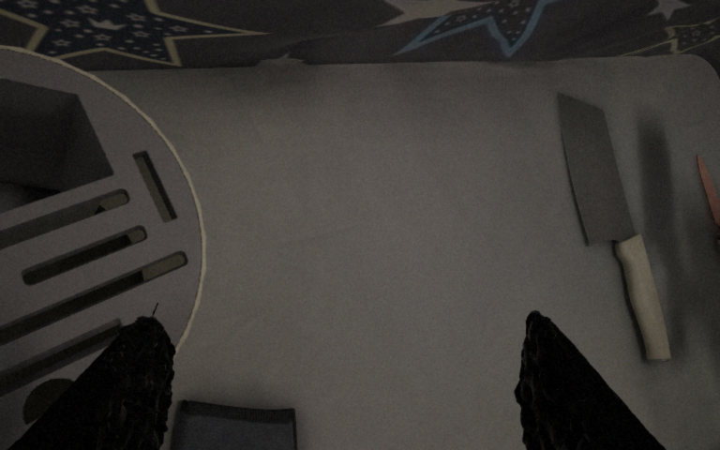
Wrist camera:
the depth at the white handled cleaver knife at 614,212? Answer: 61.5 cm.
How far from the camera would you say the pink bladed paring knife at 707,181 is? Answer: 70.0 cm.
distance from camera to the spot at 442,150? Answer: 54.5 cm.
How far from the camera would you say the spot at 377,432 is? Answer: 46.6 cm.
